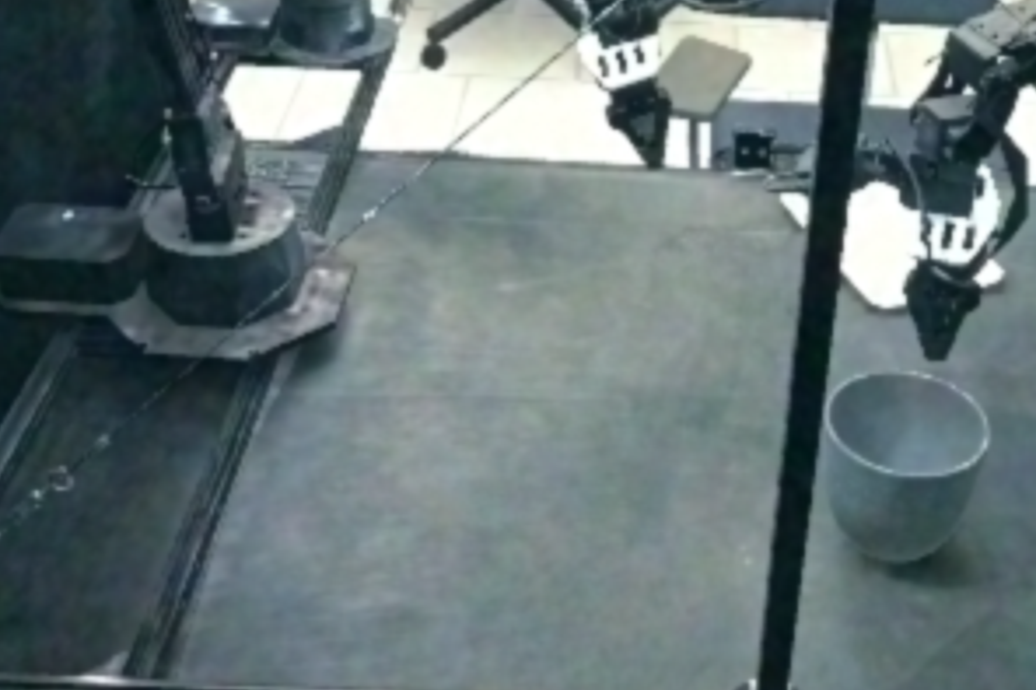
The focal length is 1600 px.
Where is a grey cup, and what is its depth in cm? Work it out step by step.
Pixel: (915, 429)
Opposite edges: (906, 372), (906, 560)
Size in pixels = 560 - 372 = 188 px
Actual size: about 14.6 cm
Distance from the camera = focal length * actual size / size in pixels = 1600 * 14.6 / 188 = 124.3 cm
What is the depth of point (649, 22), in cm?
128.3
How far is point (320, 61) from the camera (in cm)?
179.6
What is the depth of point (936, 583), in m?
1.215
